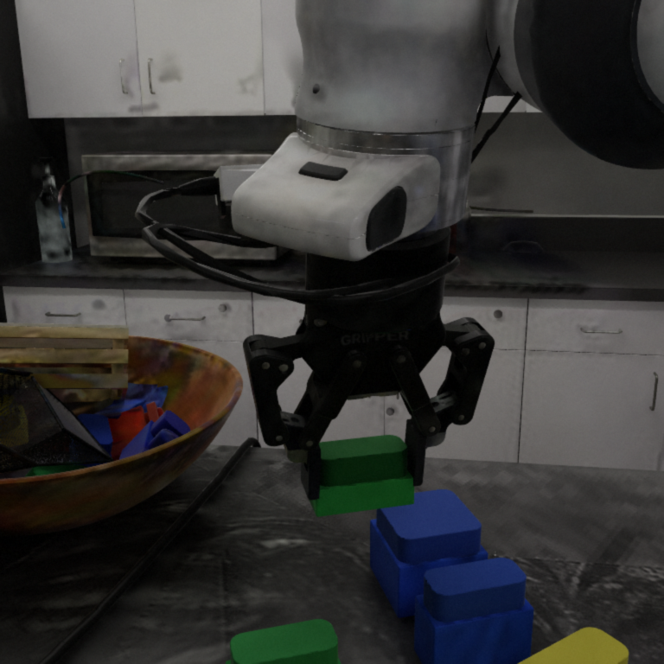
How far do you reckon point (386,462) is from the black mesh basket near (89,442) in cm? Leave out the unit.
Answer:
26.5
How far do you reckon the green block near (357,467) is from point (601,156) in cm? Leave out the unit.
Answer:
24.4
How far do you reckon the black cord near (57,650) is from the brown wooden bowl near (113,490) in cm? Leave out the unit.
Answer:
11.7
